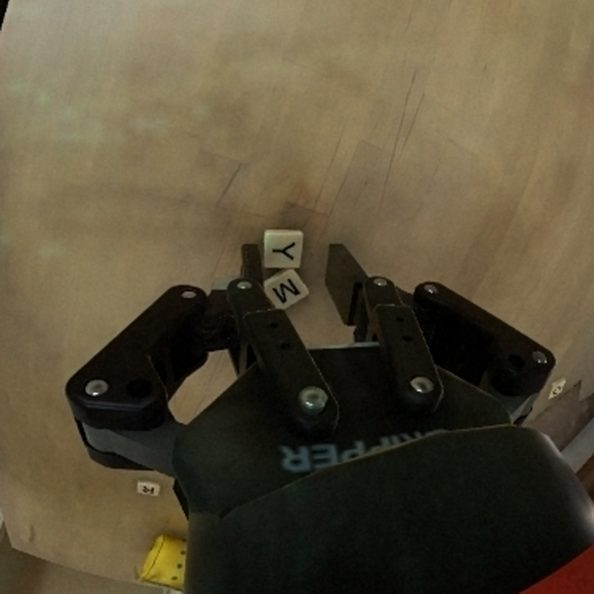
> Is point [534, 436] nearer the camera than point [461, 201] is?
yes
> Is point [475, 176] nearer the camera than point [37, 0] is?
no
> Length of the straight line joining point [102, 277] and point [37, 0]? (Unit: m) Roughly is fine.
roughly 0.15 metres
